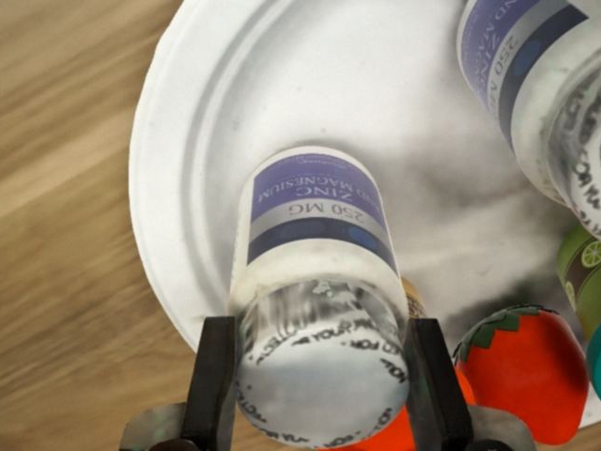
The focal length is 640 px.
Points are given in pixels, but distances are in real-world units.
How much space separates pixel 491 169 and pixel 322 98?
0.061 m

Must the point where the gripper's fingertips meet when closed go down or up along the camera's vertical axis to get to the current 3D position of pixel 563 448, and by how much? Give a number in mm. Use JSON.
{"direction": "down", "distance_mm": 71}

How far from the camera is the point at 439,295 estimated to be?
0.240 meters

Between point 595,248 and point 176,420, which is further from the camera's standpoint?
point 595,248

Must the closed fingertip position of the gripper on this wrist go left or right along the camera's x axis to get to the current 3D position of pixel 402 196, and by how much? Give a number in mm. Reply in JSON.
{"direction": "right", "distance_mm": 30}

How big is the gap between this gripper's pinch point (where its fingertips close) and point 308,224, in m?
0.029

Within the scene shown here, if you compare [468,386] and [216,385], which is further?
[468,386]

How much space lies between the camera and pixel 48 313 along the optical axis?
0.245 metres

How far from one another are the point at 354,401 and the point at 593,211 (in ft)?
0.211

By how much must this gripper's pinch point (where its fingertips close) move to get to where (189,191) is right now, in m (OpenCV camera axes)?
(-0.039, -0.039, 0.040)

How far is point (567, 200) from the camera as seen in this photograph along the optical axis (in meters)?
0.128

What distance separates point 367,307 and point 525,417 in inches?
4.09

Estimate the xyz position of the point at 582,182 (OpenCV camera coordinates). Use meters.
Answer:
(0.052, -0.008, 0.119)

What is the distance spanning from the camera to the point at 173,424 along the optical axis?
0.413 ft

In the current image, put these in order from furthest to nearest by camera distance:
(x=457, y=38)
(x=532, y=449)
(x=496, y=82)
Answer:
(x=457, y=38)
(x=496, y=82)
(x=532, y=449)

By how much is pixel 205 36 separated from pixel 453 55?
7.4cm

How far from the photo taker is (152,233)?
20.0 cm

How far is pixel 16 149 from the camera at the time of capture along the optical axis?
20.9 centimetres

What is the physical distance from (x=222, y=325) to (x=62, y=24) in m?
0.106

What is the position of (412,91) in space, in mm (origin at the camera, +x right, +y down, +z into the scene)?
(34, -41, 198)

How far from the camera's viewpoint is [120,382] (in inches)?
10.40

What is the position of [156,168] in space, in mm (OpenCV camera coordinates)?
(-42, -17, 189)

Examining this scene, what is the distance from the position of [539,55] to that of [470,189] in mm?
85

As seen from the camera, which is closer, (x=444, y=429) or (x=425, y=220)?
(x=444, y=429)

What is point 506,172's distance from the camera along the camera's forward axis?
21.3cm

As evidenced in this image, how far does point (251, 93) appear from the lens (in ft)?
0.645

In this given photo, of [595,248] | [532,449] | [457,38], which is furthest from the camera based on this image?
[595,248]
